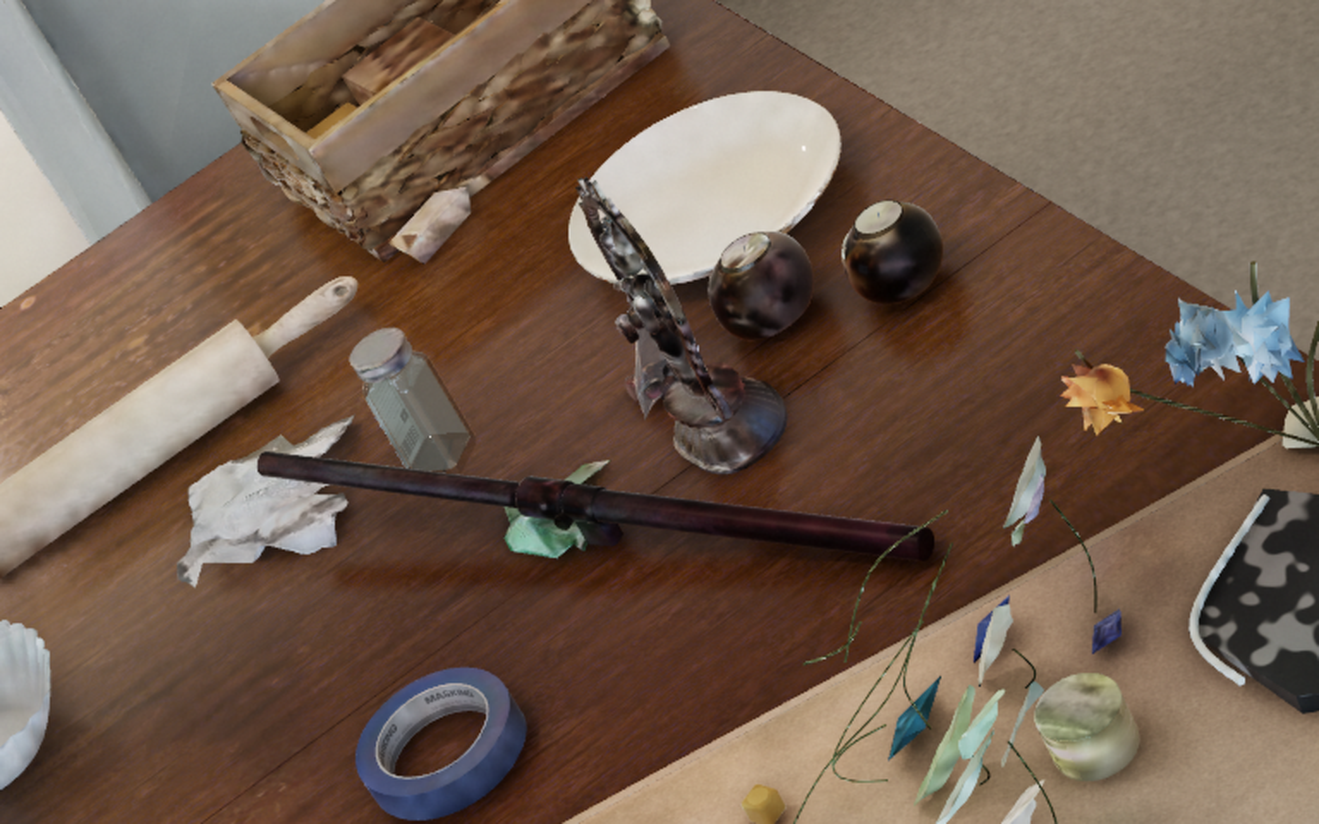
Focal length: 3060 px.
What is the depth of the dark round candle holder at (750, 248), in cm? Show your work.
Real span ~ 3.9 cm
Opposite edges: (722, 267), (768, 237)
Apparent span = sqrt((768 - 722)**2 + (267 - 237)**2) = 55 px
Depth = focal length * real span / apparent span = 3060 * 3.9 / 55 = 217.0 cm
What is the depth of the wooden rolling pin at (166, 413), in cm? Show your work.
Real span ~ 5.7 cm
Opposite edges: (145, 383), (189, 444)
Apparent span = sqrt((189 - 145)**2 + (444 - 383)**2) = 75 px
Depth = focal length * real span / apparent span = 3060 * 5.7 / 75 = 232.6 cm
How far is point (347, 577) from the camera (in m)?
2.143
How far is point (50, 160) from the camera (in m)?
3.945
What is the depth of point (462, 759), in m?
1.912
